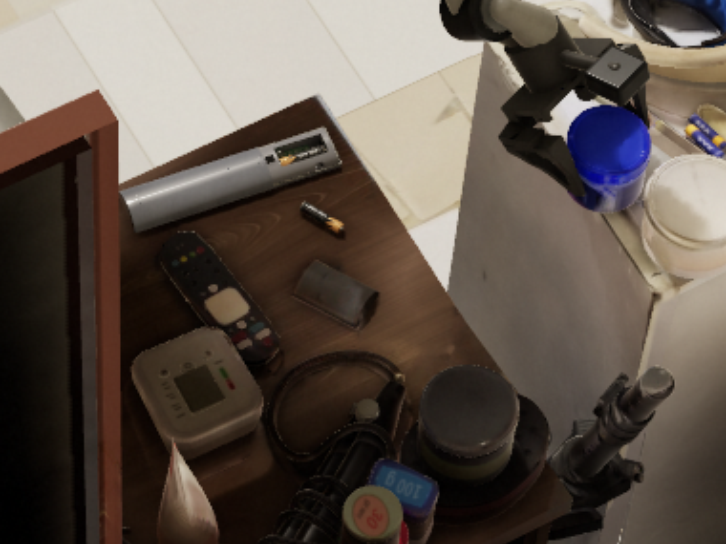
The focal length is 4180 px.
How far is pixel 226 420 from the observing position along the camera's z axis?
3687 mm

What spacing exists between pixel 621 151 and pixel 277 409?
0.386 meters

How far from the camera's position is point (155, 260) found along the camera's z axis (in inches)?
150.46

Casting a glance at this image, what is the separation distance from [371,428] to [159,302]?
0.252 metres

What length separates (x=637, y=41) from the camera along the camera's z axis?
3.784 m

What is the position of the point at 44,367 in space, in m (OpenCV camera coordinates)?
(-0.231, 0.069, 3.031)

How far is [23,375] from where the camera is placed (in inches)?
119.04

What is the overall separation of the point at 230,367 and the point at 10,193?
3.066 ft

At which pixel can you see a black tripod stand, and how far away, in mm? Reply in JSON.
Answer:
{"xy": [604, 478], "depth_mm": 3864}

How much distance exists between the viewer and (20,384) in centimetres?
303.2

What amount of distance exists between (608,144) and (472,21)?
18.2 centimetres

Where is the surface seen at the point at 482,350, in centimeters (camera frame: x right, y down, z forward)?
(10.8, 7.1, 378.8)

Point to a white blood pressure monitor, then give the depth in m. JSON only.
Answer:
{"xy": [205, 365], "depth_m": 3.727}

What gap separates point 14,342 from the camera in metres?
2.977

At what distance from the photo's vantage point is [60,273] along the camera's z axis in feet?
9.620

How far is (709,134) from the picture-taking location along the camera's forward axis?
12.393ft
